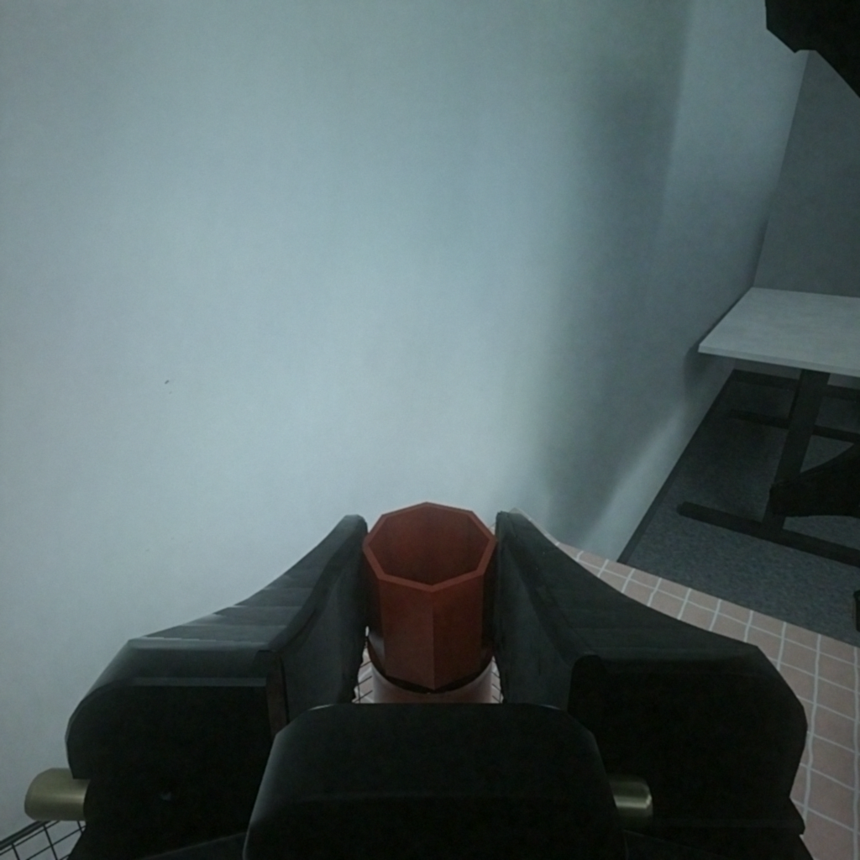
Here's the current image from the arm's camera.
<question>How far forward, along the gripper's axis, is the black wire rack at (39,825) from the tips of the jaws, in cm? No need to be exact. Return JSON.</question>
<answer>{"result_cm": 8}</answer>
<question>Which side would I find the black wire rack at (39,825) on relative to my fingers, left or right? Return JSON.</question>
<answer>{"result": "left"}</answer>
